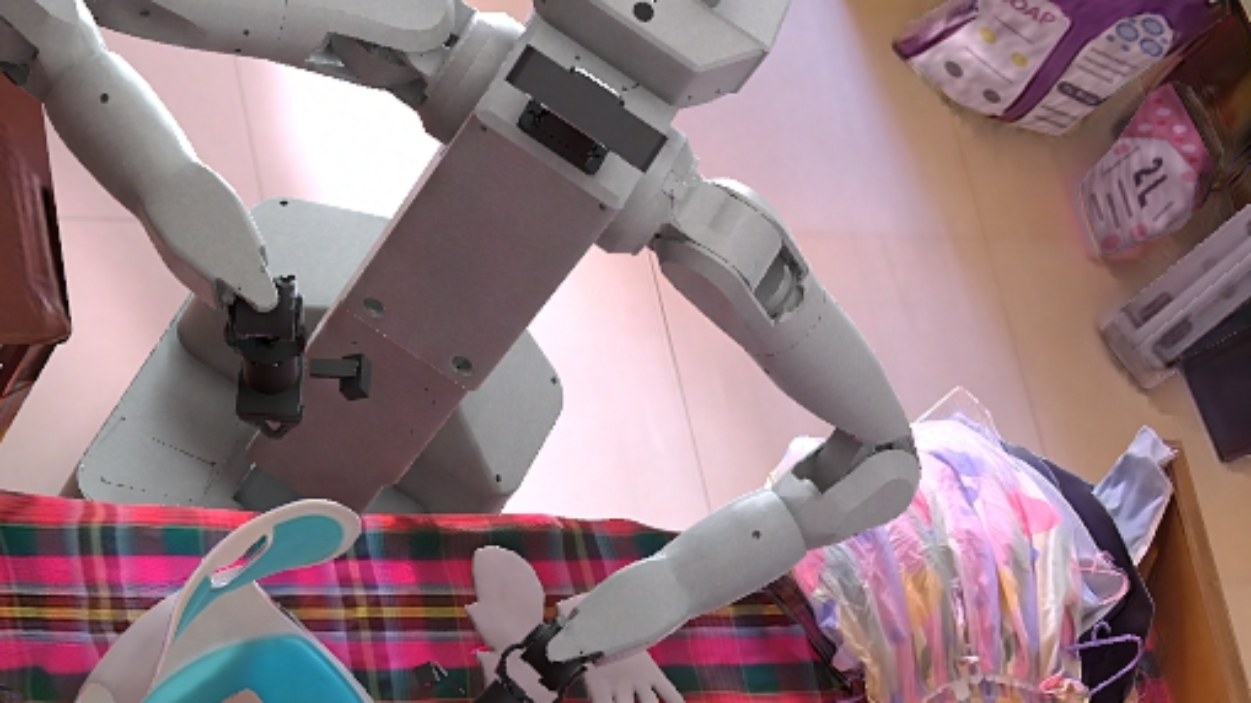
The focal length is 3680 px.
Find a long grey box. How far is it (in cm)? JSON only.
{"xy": [1131, 337], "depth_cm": 567.9}
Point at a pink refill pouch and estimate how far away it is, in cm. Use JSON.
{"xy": [1151, 195], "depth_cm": 567.1}
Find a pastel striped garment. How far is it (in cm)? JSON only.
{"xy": [1003, 522], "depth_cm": 460.9}
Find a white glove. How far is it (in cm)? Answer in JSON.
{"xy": [603, 691], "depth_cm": 444.7}
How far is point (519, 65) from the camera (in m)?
3.760
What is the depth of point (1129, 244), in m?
5.727
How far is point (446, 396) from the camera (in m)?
4.342
